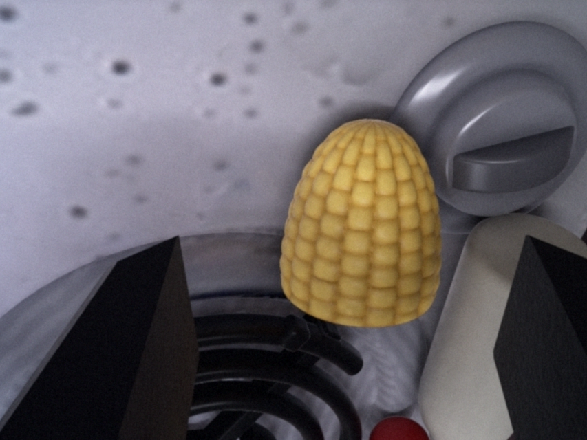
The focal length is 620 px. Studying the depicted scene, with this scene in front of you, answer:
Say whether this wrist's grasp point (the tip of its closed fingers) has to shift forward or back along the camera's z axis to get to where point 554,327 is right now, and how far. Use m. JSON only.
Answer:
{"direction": "back", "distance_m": 0.018}

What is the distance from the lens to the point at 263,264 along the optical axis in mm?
147

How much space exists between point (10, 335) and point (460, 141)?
0.11 metres

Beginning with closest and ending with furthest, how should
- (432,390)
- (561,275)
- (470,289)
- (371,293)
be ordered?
(561,275) → (371,293) → (470,289) → (432,390)

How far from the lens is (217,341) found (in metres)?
0.14

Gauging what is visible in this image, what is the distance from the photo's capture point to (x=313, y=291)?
123mm

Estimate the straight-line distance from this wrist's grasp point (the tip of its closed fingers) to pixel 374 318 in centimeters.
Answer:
3.2

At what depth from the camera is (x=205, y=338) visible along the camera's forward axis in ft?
0.47

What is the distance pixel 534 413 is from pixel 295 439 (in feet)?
0.42

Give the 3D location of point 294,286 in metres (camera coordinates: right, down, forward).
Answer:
(0.000, 0.014, 0.126)

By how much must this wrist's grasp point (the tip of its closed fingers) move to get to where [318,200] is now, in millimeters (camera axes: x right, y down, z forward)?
(-3, -15, 29)

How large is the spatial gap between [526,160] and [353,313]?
5.1cm

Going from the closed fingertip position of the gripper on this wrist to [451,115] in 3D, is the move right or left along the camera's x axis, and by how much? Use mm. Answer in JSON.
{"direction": "right", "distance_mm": 26}

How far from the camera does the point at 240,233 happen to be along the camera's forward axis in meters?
0.15

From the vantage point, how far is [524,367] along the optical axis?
8.3 centimetres

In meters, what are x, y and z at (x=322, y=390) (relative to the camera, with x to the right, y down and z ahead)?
(0.008, 0.046, 0.165)

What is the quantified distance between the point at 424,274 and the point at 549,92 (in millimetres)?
49

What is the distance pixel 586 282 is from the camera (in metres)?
0.07

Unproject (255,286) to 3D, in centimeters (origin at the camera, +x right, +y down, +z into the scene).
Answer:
(-0.9, 1.6, 14.8)

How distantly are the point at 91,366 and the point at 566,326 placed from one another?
0.05m

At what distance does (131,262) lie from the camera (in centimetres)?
7.9

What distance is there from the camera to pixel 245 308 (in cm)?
15.9

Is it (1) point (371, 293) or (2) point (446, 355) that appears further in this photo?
(2) point (446, 355)

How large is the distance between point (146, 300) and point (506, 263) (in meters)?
0.09

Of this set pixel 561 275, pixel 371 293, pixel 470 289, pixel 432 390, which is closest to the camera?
pixel 561 275

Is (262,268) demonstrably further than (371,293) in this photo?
Yes

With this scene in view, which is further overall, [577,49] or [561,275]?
[577,49]
